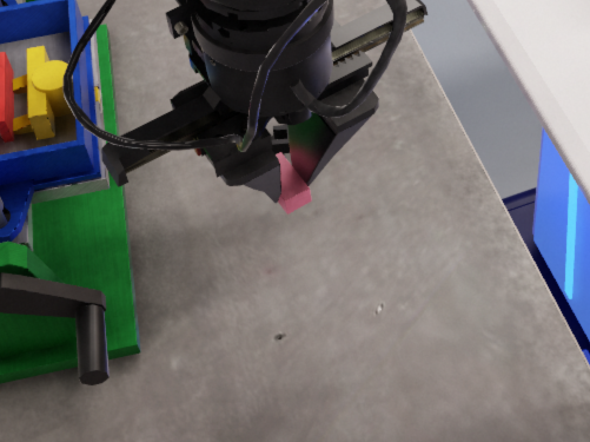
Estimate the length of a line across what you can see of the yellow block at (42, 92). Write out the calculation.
True size ≈ 5.5 cm
Endpoints: (42, 45), (42, 139)
Size in the image = 139 - 45 = 94 px
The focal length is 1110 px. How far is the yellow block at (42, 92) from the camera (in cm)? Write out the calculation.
Distance from the camera = focal length · true size / size in the image = 1110 · 5.5 / 94 = 64.9 cm
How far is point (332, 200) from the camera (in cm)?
67.5
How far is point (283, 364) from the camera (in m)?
0.608
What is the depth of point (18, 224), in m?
0.568
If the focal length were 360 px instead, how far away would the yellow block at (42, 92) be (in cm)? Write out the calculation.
Distance from the camera = focal length · true size / size in the image = 360 · 5.5 / 94 = 21.1 cm
